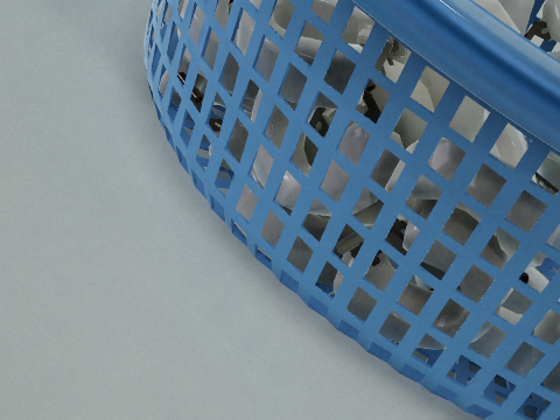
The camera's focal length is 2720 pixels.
sensor-to-pixel (282, 131) distance: 66 centimetres
pixel (433, 238) z-depth: 62 centimetres
pixel (313, 190)–pixel (151, 68) distance: 8 centimetres
pixel (282, 131)–pixel (323, 279) distance: 4 centimetres
direct distance pixel (187, 163)–pixel (273, 264): 4 centimetres
